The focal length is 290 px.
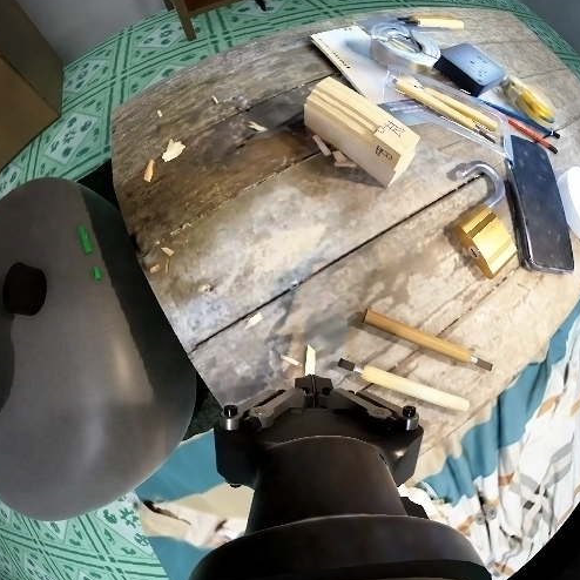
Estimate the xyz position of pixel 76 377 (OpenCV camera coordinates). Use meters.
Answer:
(-0.226, 0.092, 0.244)

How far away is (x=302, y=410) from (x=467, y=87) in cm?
41.3

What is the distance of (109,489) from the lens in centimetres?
24.8

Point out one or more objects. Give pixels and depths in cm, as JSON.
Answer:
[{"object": "blue-grey box", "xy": [465, 56], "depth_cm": 25.6}, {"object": "dark smartphone", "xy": [539, 248], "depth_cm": 22.9}, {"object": "brass padlock", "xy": [483, 244], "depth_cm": 22.4}, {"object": "wooden handled chisel", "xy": [377, 318], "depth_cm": 22.3}, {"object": "pale carved wood block", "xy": [395, 139], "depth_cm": 20.2}]

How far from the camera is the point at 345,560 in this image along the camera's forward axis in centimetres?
2.9

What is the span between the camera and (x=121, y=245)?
344 mm

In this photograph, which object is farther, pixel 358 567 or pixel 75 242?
pixel 75 242

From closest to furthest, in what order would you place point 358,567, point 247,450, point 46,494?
point 358,567
point 247,450
point 46,494

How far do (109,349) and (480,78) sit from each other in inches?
21.55

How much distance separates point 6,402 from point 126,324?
22.5 centimetres

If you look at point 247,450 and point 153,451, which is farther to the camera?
point 153,451

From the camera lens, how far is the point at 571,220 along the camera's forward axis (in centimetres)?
23.4

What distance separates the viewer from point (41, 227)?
27.5cm

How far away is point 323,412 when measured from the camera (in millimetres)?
132

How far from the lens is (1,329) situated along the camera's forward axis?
0.816 feet

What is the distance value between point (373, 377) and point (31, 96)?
1086 millimetres

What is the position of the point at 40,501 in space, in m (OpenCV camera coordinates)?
(-0.347, 0.290, 0.220)

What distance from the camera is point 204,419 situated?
471mm
